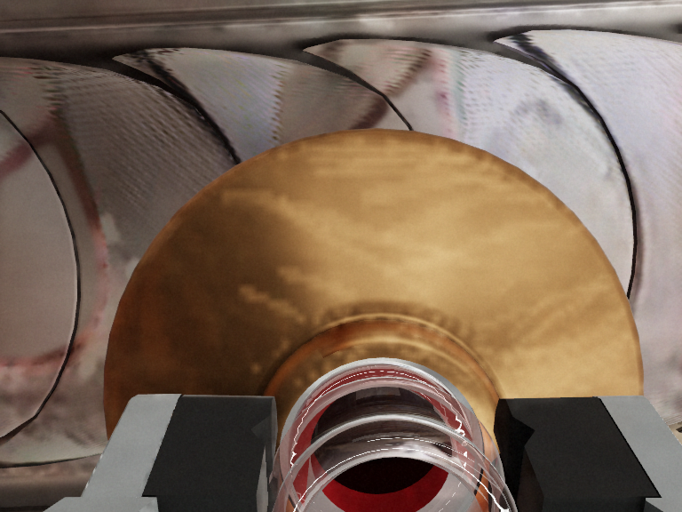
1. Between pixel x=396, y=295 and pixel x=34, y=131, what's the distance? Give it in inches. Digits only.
9.3
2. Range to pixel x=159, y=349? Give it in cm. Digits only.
9.2
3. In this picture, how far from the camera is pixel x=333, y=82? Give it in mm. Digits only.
272
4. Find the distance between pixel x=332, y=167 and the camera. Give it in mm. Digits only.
91
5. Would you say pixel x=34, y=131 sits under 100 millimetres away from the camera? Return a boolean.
False
